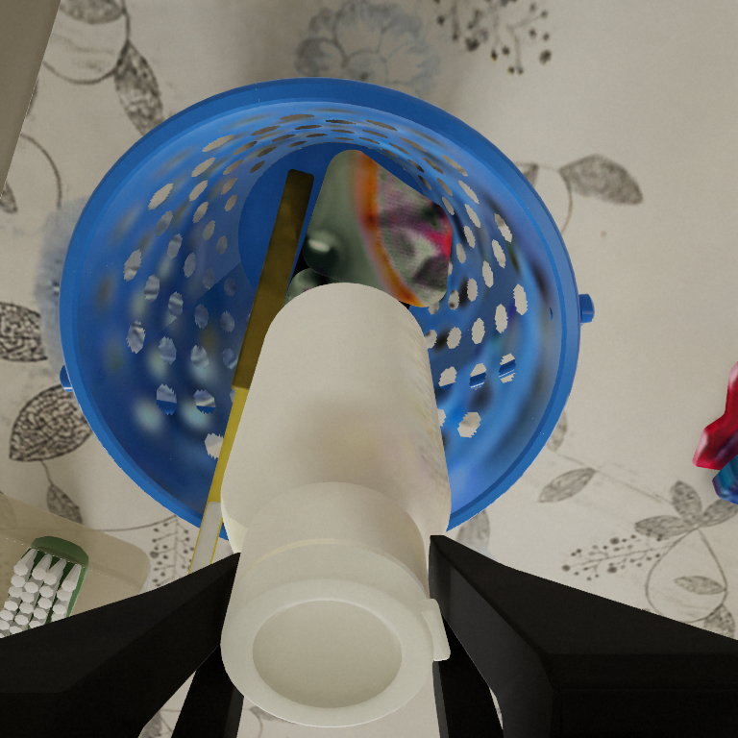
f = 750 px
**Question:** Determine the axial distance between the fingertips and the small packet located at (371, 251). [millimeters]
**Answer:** Roughly 143 millimeters ahead of the tips.

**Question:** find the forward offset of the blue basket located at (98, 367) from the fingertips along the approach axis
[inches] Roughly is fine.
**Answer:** About 3 inches.

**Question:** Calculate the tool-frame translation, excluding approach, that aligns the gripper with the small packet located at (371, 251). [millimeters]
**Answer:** It's 6 millimeters to the right and 40 millimeters up.

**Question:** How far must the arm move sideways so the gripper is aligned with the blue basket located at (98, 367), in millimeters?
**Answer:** 71 millimeters to the left, more or less.

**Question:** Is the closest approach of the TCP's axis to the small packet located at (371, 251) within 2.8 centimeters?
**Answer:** nope

